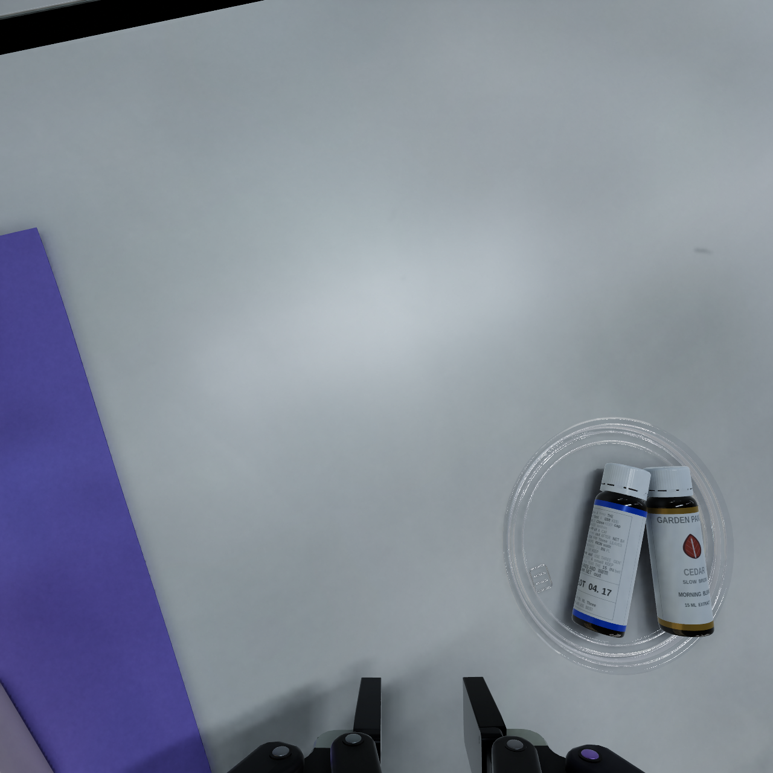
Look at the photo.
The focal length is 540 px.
To line the hand up with point [659, 542], how far left or right, and how far up or down?
A: 0.12 m left, then 0.04 m down
B: 0.12 m right, then 0.04 m up
C: 0.12 m left, then 0.04 m up
D: 0.12 m right, then 0.04 m down
B
How much reach is still needed along the approach axis to get level with point [563, 155]?
A: 0.05 m
B: 0.09 m
B
I need to line up with point [563, 155]. How far sideways?
A: 0.09 m left
B: 0.09 m right
B
Along the line the hand is pointing, how far ahead of the fingertips does point [659, 542] lie?
A: 0.28 m
B: 0.07 m
C: 0.14 m
D: 0.03 m
B
